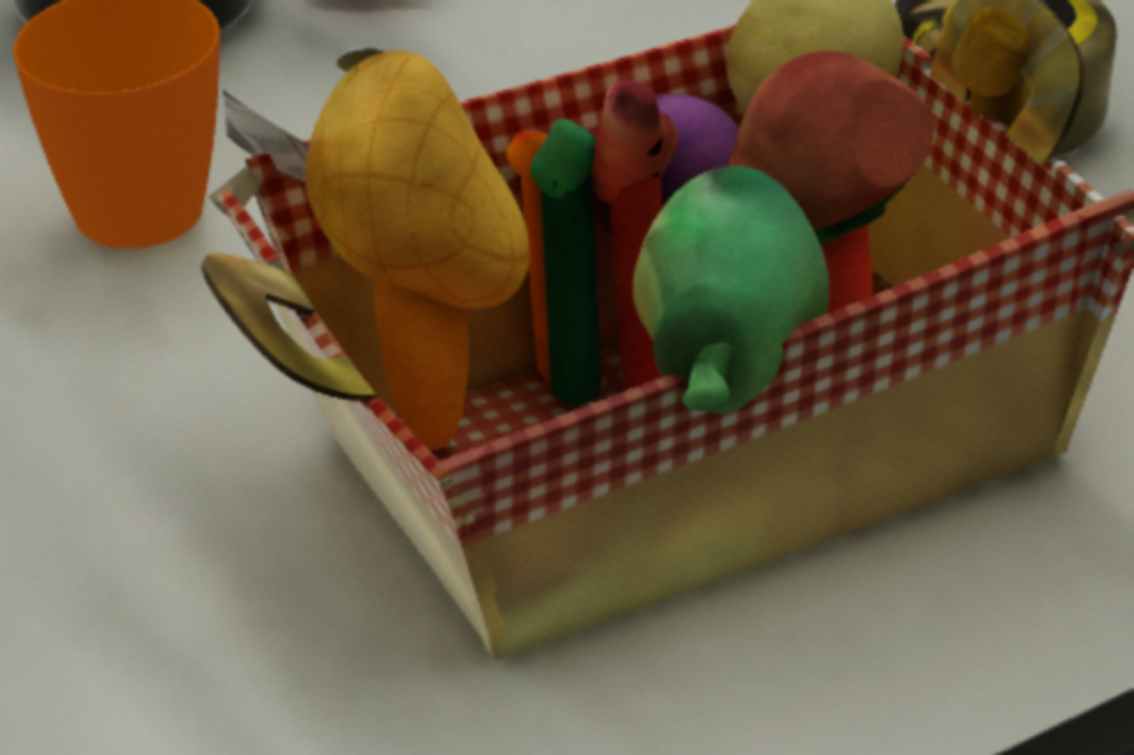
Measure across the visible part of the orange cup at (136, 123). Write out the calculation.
True span ≈ 6.8 cm
Edge pixels: (35, 123), (215, 123)
Apparent span = 215 − 35 = 180 px
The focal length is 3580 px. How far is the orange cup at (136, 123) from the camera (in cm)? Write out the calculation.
Depth = focal length × true span / apparent span = 3580 × 6.8 / 180 = 135.2 cm
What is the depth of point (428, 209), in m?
1.15
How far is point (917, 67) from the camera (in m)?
1.26
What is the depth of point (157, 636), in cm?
119.7
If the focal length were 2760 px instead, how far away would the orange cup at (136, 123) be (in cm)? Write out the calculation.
Depth = focal length × true span / apparent span = 2760 × 6.8 / 180 = 104.3 cm
